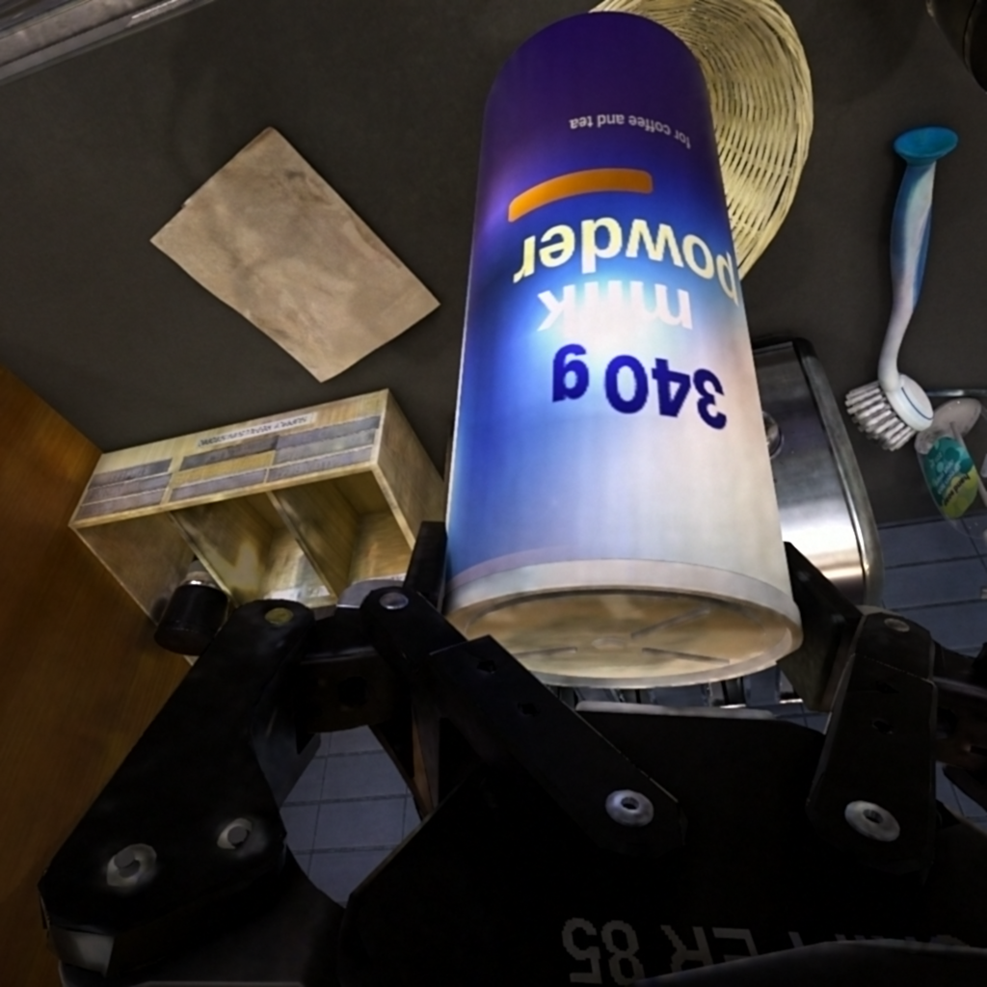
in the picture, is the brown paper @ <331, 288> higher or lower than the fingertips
Higher
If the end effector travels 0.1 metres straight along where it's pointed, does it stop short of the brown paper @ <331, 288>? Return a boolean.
True
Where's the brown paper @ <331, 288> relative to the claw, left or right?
Left
